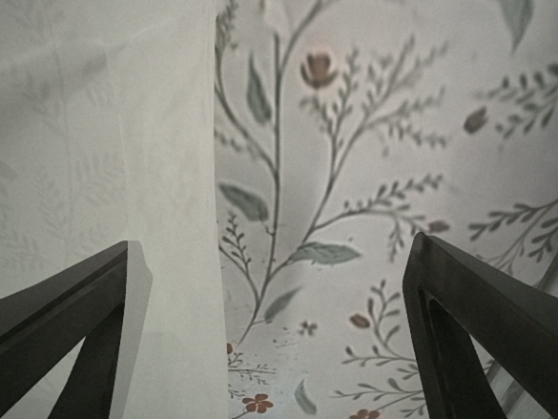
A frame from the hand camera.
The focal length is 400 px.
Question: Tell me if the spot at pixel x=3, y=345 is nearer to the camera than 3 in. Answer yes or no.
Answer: yes

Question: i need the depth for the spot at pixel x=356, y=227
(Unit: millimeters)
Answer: approx. 162 mm

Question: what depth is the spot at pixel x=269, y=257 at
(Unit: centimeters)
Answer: approx. 17.3 cm

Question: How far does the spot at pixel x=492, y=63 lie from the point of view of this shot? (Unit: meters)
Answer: approx. 0.126 m

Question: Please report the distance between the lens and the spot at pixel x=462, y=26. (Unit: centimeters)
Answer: approx. 12.1 cm

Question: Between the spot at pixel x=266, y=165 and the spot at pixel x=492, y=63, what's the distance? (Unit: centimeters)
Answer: approx. 8.3 cm

